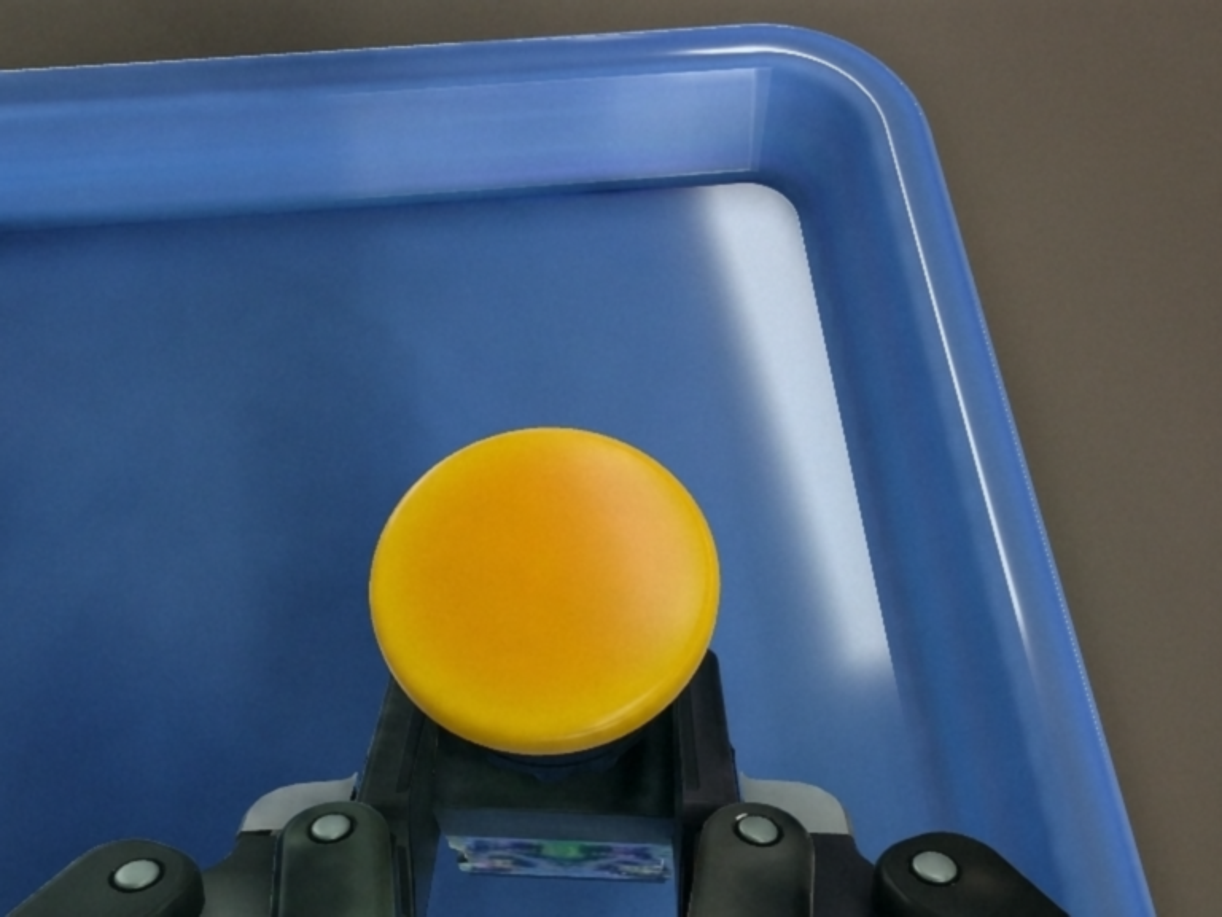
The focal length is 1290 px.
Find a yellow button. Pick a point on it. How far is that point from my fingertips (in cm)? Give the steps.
Where the fingertips would meet: at (558, 704), depth ~ 18.2 cm
Yellow button: at (597, 578), depth ~ 13.6 cm
Forward = object depth - fingertip depth = 13.6 - 18.2 = -4.6 cm
Right of the fingertips ~ 0.6 cm
Down from the fingertips ~ -2.2 cm
Distance = sqrt(forward**2 + right**2 + down**2) = sqrt((-4.6)**2 + 0.6**2 + (-2.2)**2) = 5.1 cm
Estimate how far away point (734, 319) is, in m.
0.30
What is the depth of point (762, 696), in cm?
25.3
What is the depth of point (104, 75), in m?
0.30
